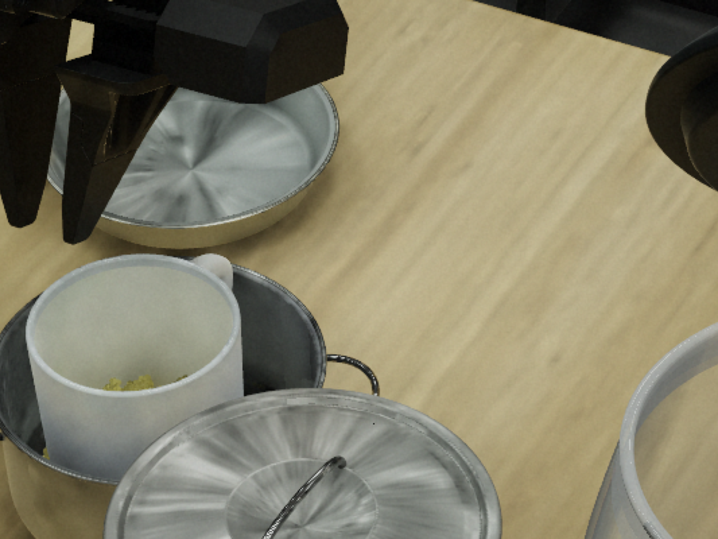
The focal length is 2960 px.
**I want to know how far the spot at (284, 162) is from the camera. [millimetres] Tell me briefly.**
Its depth is about 1205 mm.

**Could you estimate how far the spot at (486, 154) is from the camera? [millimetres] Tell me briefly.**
Estimated at 1206 mm.

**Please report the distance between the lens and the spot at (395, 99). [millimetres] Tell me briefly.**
Close to 1237 mm.

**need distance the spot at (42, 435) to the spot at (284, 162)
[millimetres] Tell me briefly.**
Around 182 mm, point to point.

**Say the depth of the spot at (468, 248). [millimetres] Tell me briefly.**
Close to 1161 mm.

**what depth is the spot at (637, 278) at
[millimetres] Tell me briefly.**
Approximately 1144 mm.

